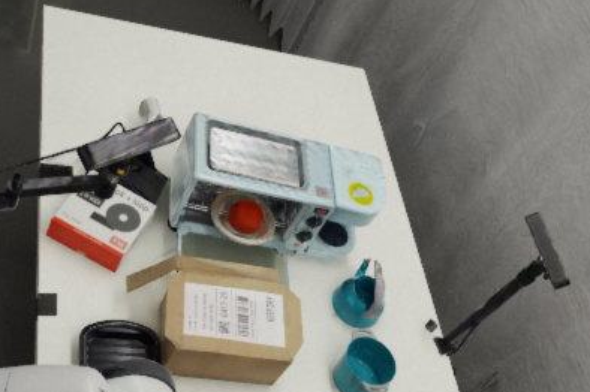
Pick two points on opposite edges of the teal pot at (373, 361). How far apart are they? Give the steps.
Physical size: about 12.1 cm
Edge pixels: (341, 354), (389, 381)
Size in pixels = sqrt((389 - 341)^2 + (381 - 354)^2) = 55 px
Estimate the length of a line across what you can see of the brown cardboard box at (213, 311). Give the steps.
Physical size: about 23.5 cm
Edge pixels: (207, 378), (219, 260)
Size in pixels = sqrt((219 - 207)^2 + (378 - 260)^2) = 119 px
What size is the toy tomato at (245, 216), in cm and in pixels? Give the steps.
Physical size: about 7.7 cm
Edge pixels: (233, 204), (259, 230)
Size in pixels = sqrt((259 - 233)^2 + (230 - 204)^2) = 37 px
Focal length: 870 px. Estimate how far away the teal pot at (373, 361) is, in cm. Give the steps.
Depth = focal length * physical size / size in pixels = 870 * 12.1 / 55 = 191.4 cm
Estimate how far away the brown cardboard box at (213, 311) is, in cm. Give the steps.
Depth = focal length * physical size / size in pixels = 870 * 23.5 / 119 = 171.8 cm
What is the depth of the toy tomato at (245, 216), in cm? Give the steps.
Depth = focal length * physical size / size in pixels = 870 * 7.7 / 37 = 181.1 cm
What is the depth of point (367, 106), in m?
2.469
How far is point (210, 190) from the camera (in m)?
1.943
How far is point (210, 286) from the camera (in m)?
1.704
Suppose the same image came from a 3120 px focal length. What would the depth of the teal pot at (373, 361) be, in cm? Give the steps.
Depth = focal length * physical size / size in pixels = 3120 * 12.1 / 55 = 686.4 cm
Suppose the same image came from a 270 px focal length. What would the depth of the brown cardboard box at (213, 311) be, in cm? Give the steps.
Depth = focal length * physical size / size in pixels = 270 * 23.5 / 119 = 53.3 cm
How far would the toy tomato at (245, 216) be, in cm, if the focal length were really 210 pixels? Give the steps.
Depth = focal length * physical size / size in pixels = 210 * 7.7 / 37 = 43.7 cm
